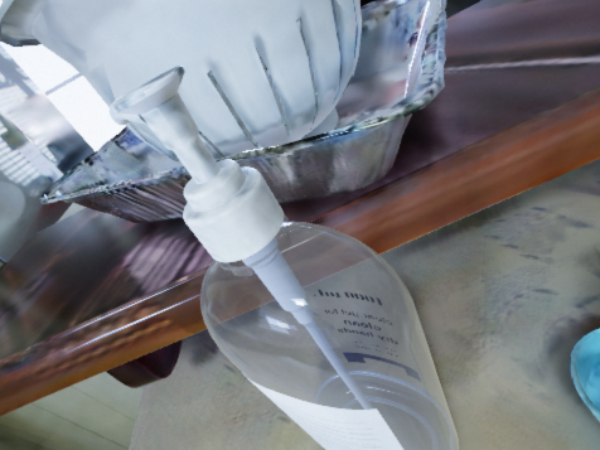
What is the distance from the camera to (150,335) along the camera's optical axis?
21.4cm

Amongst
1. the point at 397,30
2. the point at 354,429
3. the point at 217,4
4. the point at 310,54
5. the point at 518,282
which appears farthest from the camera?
the point at 397,30

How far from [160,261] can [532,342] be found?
0.938ft

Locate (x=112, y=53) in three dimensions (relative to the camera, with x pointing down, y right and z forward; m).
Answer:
(-0.095, -0.104, 0.173)

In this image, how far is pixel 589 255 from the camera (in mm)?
279

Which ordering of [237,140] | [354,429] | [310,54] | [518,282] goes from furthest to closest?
[518,282] → [237,140] → [310,54] → [354,429]

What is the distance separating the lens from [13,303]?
0.291 meters

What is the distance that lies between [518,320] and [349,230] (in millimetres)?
176

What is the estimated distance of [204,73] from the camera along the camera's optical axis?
174 mm

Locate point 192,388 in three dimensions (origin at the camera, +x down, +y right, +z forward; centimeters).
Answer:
(17.4, -11.6, 33.6)

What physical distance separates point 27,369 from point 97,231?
160mm

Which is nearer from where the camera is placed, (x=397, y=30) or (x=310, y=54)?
(x=310, y=54)

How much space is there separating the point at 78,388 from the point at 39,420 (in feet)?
0.387

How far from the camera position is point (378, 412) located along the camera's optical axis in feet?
0.409

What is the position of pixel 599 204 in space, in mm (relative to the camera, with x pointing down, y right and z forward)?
(-19, 278, 310)

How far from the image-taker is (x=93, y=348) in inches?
8.37

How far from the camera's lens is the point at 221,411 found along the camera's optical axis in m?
0.304

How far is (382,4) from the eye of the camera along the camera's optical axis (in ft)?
1.045

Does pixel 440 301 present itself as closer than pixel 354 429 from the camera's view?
No

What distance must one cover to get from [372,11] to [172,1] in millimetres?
243

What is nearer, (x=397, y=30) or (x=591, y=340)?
(x=591, y=340)

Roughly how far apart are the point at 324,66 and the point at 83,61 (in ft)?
0.481

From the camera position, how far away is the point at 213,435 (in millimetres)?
289
